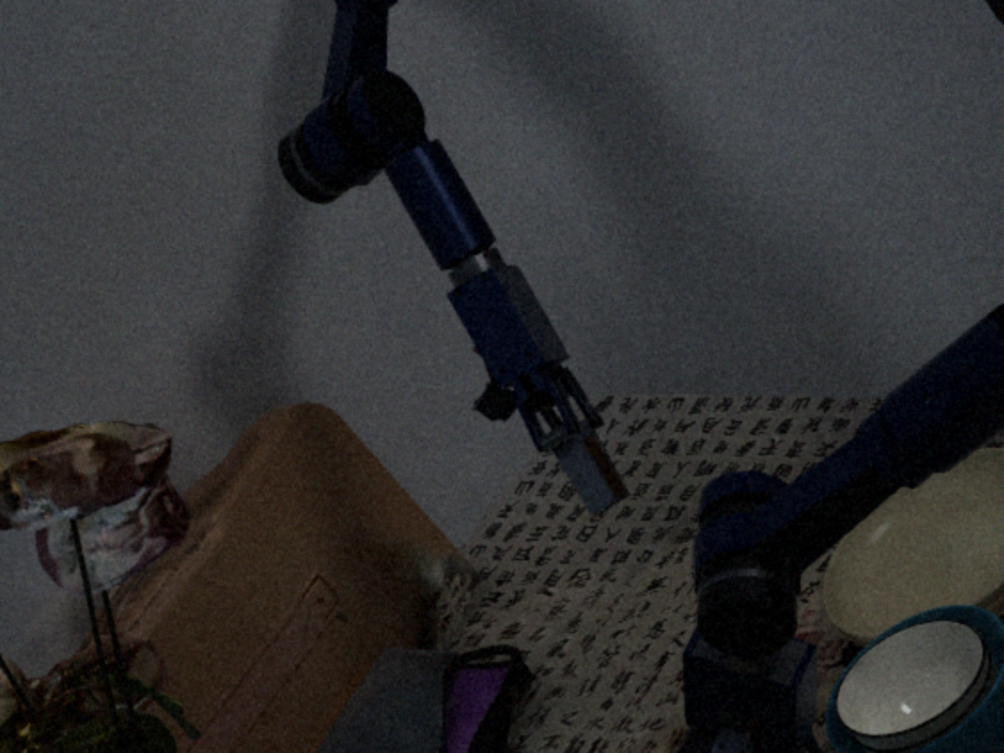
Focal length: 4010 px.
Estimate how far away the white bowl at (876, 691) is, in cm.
281.2
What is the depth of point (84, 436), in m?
2.818
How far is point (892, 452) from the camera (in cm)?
241.7
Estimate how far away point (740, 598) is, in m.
2.484
